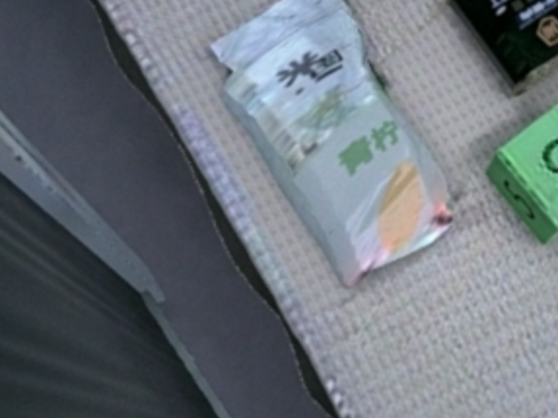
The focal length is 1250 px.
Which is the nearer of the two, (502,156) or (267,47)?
(502,156)

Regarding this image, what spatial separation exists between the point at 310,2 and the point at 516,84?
0.565 ft

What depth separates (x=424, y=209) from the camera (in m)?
0.937

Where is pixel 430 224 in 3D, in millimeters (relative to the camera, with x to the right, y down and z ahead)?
(114, 12, 937)

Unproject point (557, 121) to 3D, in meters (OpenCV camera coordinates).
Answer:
(0.201, -0.063, 0.891)

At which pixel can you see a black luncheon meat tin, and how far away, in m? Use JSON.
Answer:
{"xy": [557, 28], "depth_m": 0.927}

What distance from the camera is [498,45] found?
931mm

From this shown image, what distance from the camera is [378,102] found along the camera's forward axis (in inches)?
37.12

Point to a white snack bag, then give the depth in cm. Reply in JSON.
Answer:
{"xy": [282, 53], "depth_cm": 95.5}

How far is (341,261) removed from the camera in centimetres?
93.6

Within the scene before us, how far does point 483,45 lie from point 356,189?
0.150 metres

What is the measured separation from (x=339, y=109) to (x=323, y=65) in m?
0.037

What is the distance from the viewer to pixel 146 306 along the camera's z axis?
1540 millimetres

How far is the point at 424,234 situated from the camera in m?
0.937

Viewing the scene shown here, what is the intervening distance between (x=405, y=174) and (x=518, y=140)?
0.303ft

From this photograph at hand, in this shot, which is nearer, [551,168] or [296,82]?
[551,168]

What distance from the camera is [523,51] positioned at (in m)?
0.924

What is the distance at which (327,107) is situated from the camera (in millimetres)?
941
